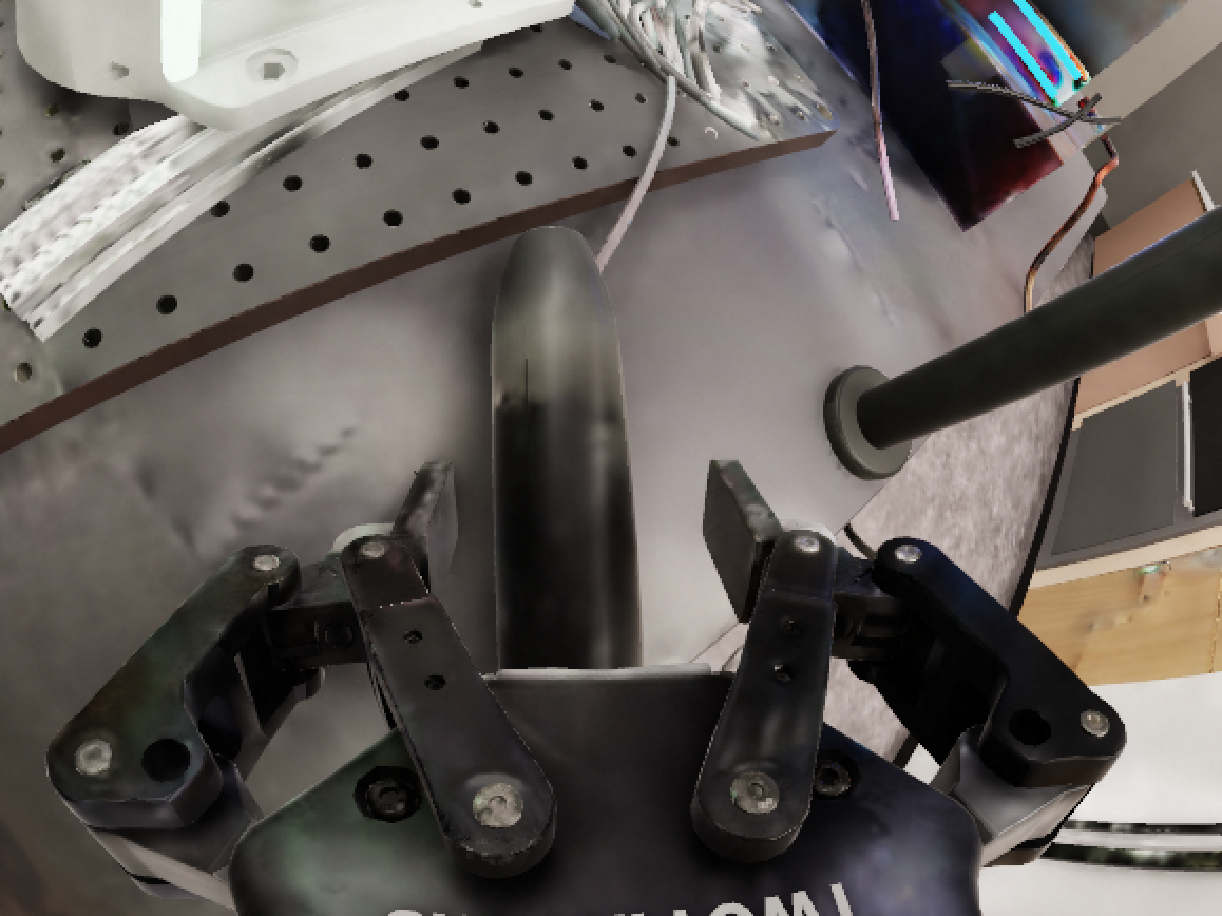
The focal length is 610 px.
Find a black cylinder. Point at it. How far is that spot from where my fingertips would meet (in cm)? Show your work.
Where the fingertips would meet: at (578, 489), depth: about 15.1 cm
Black cylinder: at (570, 585), depth: about 14.3 cm
Forward = object depth - fingertip depth = 14.3 - 15.1 = -0.8 cm
Right of the fingertips: about -0.2 cm
Down from the fingertips: about 2.2 cm
Straight-line distance = sqrt(forward^2 + right^2 + down^2) = sqrt((-0.8)^2 + (-0.2)^2 + 2.2^2) = 2.3 cm
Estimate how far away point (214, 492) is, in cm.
15.7
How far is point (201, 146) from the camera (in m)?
0.147
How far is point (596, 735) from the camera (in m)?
0.065
